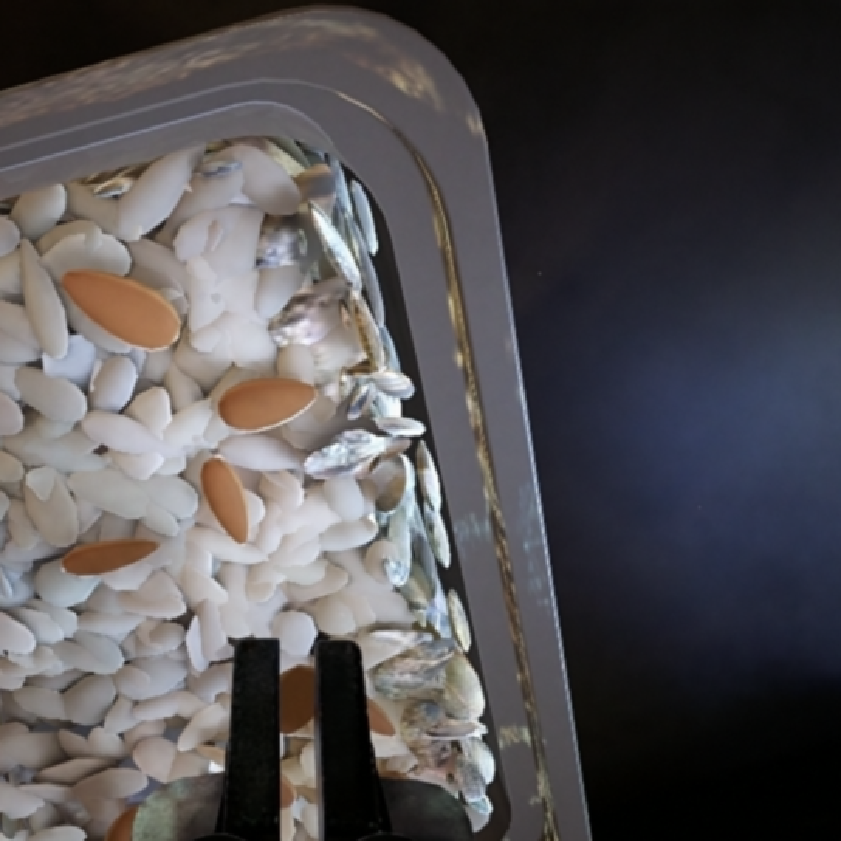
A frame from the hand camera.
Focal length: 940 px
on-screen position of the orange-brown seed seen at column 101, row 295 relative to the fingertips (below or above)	Above.
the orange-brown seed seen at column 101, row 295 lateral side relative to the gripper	Left.
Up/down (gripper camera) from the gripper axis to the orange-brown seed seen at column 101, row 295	Up.
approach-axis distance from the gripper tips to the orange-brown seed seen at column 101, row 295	0.015 m.
